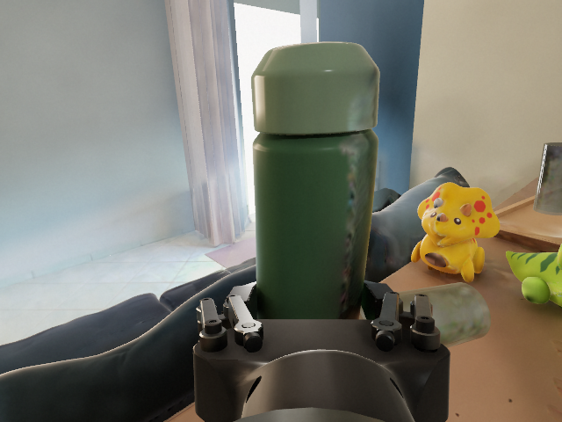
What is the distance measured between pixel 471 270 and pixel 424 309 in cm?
38.2

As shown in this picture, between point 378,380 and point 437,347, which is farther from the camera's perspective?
point 437,347

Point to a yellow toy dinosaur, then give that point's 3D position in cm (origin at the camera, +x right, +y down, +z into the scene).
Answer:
(457,217), at (23.0, 0.9, 42.6)

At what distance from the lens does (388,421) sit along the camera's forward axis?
6.8 cm

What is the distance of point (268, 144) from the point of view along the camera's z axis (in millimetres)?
157

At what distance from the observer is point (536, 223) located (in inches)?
25.19

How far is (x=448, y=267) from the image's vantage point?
0.45m

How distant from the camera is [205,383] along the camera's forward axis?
113 mm

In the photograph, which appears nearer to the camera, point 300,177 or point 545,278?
point 300,177

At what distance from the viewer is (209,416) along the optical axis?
0.11 meters

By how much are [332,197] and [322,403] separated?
9.8 cm

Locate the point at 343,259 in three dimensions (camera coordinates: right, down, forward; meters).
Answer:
(0.033, 0.025, 0.169)

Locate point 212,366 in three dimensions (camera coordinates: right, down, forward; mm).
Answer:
(-23, 52, 110)

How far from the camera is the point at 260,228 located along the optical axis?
17.8cm

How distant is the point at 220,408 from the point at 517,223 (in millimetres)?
725

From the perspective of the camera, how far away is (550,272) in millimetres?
389

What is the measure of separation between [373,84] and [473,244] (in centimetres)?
41.7

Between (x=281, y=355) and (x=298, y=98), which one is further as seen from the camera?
(x=298, y=98)
